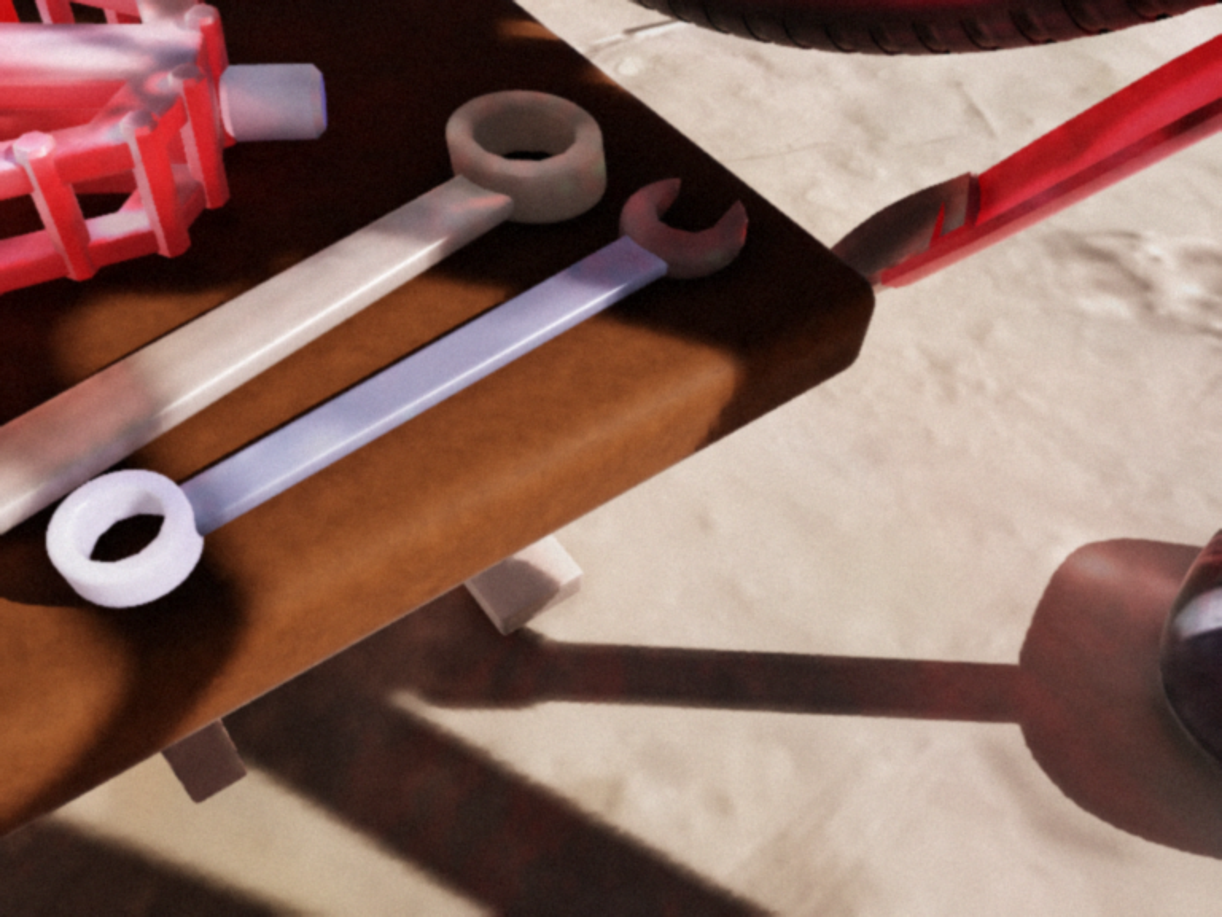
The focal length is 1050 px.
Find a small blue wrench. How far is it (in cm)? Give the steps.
Pixel: (511, 331)
Edges: (61, 573), (744, 210)
Size in pixels = √((744 − 61)² + (573 − 210)²) = 773 px
True size ≈ 12.1 cm
Depth = focal length × true size / size in pixels = 1050 × 12.1 / 773 = 16.4 cm
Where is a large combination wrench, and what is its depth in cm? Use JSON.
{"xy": [258, 316], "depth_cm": 16.0}
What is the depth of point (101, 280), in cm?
17.2
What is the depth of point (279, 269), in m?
0.18
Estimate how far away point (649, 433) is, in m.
0.17
